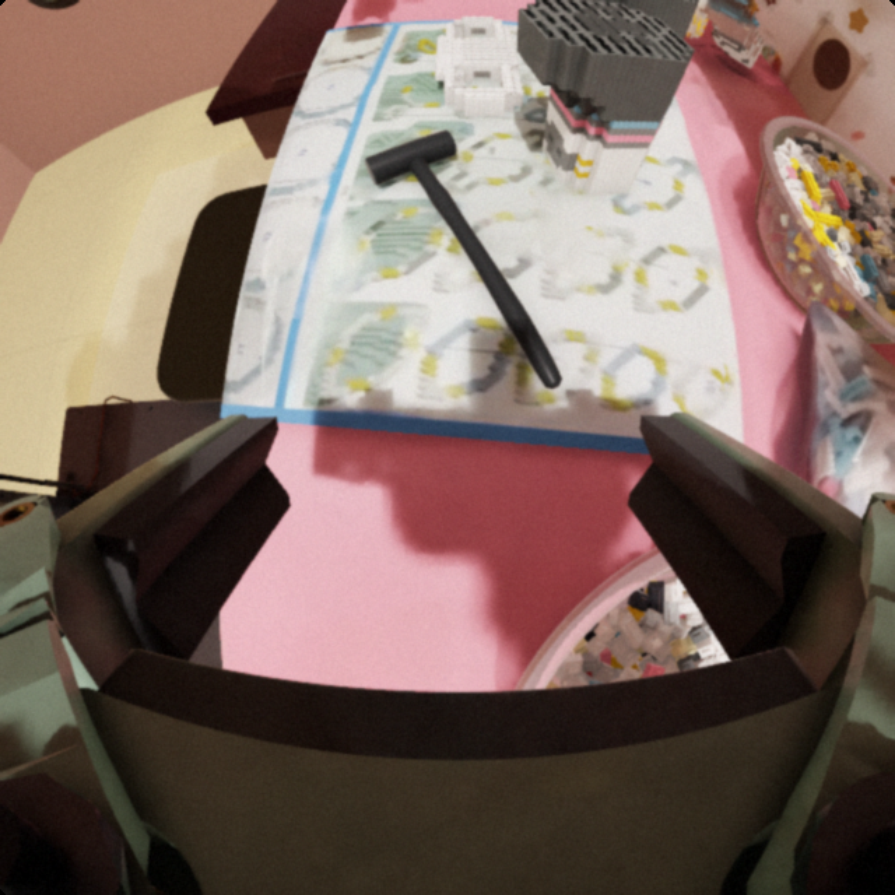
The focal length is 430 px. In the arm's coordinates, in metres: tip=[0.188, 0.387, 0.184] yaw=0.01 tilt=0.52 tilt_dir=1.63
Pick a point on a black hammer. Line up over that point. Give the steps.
Black hammer: at (537, 354)
Spot straight below the gripper: (464, 476)
Error right in the picture ≈ 0.034 m
Error up in the picture ≈ 0.054 m
Picture right, in the arm's axes = (cos(yaw), sin(yaw)) = (cos(0.01), sin(0.01)) = (1.000, 0.010)
Picture up, in the arm's axes = (-sin(yaw), cos(yaw)) = (-0.010, 1.000)
Move = error right × picture right + error up × picture up = 0.034 × (1.000, 0.010) + 0.054 × (-0.010, 1.000) = (0.033, 0.054) m
Target = tip + move = (0.188, 0.387) + (0.033, 0.054) = (0.221, 0.441) m
Length of the move = √(0.033² + 0.054²) = 0.063 m
Lined up before the move (within 0.02 m)? 0.063 ≥ 0.02, so no
